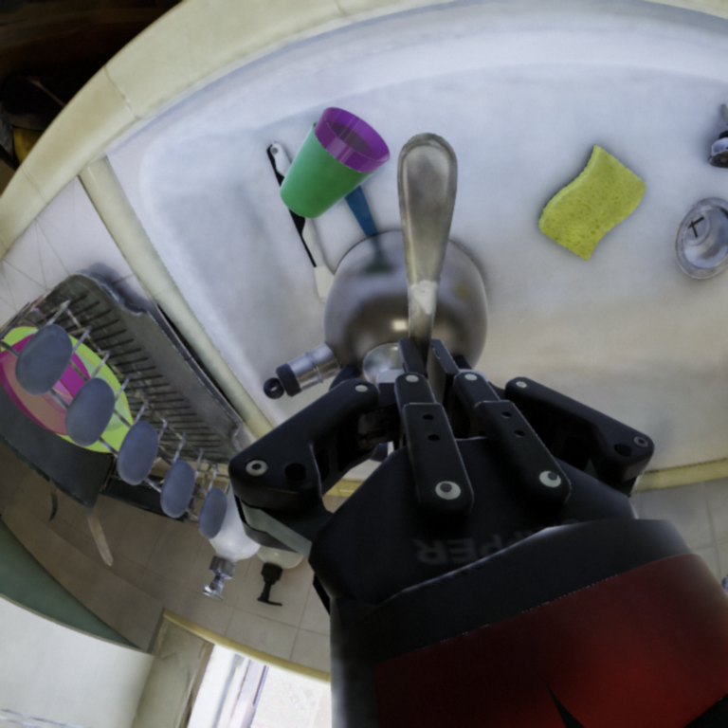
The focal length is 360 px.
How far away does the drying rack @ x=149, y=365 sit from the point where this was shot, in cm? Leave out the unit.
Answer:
33.7
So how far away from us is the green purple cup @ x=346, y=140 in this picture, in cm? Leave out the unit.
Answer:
32.6
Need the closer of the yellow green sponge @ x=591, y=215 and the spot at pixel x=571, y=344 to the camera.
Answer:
yellow green sponge @ x=591, y=215
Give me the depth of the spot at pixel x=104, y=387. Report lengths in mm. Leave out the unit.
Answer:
255
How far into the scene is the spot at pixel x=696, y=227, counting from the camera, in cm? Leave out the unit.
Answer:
32.8
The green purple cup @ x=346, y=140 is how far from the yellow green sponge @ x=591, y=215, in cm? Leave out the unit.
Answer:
26.6
